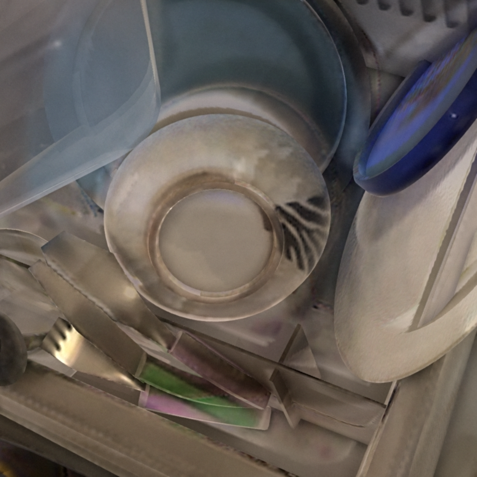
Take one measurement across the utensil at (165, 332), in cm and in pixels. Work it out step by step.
Real span ≈ 14.4 cm
Opposite edges: (54, 237), (253, 406)
Apparent span = √((253 - 54)² + (406 - 237)²) = 261 px
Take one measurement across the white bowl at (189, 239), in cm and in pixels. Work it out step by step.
Real span ≈ 11.6 cm
Opposite edges: (159, 129), (277, 303)
Apparent span = √((277 - 159)² + (303 - 129)²) = 210 px
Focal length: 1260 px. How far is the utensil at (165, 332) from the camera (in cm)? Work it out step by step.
Depth = focal length · real span / apparent span = 1260 · 14.4 / 261 = 69.5 cm
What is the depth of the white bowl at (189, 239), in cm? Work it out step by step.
Depth = focal length · real span / apparent span = 1260 · 11.6 / 210 = 69.6 cm
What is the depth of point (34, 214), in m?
0.830
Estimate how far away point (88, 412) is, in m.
0.659
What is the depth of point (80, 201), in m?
0.826
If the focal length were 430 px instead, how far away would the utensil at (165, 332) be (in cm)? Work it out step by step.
Depth = focal length · real span / apparent span = 430 · 14.4 / 261 = 23.7 cm
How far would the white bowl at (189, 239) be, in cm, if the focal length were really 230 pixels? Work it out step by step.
Depth = focal length · real span / apparent span = 230 · 11.6 / 210 = 12.7 cm
